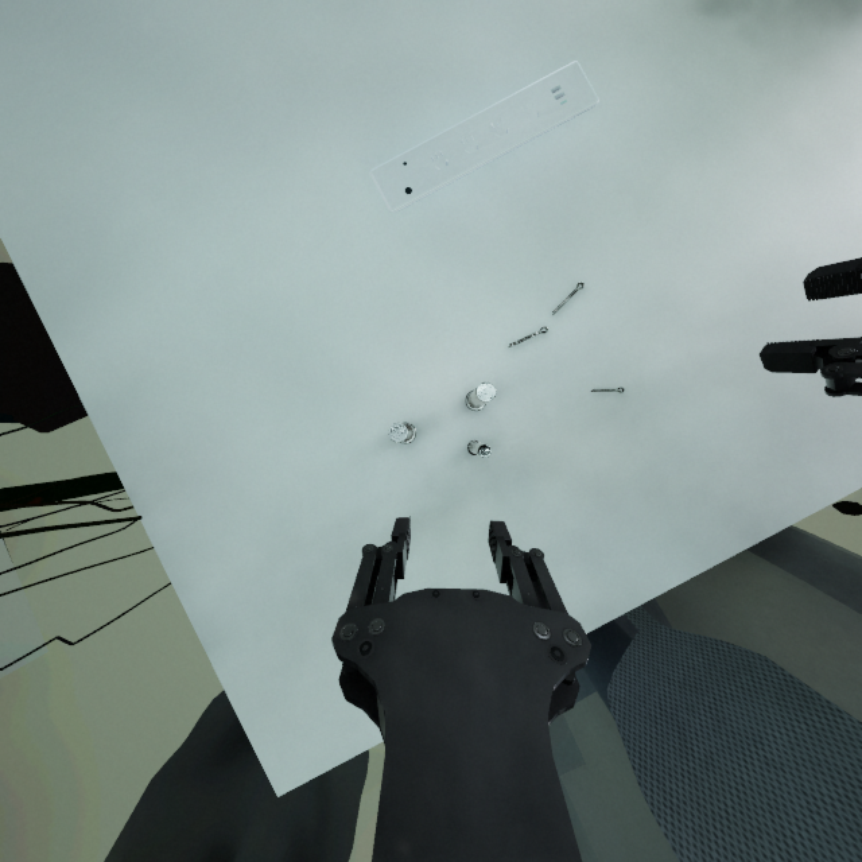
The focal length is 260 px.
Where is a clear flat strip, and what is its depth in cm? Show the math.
Position in the image: (441, 162)
Edges: (378, 193), (589, 81)
Size in the image = √((589 - 378)² + (193 - 81)²) = 239 px
Physical size ≈ 29.3 cm
Distance = focal length × physical size / size in the image = 260 × 29.3 / 239 = 31.9 cm
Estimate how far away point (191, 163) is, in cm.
32.5
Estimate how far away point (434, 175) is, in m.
0.317
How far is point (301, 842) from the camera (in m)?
0.503
